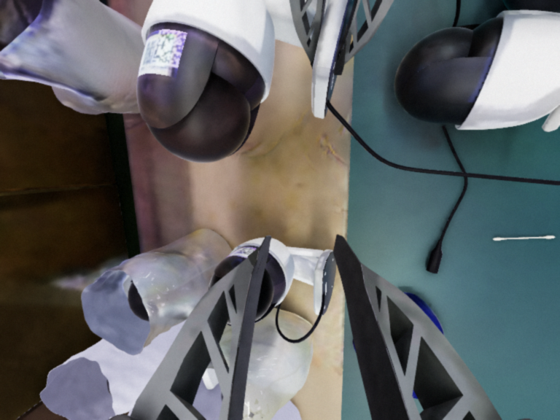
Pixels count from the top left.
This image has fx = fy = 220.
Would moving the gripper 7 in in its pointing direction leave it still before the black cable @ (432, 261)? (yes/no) No.
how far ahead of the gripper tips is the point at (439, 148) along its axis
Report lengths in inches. Approximately 8.8 in.
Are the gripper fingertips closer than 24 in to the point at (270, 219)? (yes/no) Yes.
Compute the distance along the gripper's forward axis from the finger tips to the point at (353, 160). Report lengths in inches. Approximately 9.7 in.
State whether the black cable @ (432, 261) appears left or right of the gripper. Right.
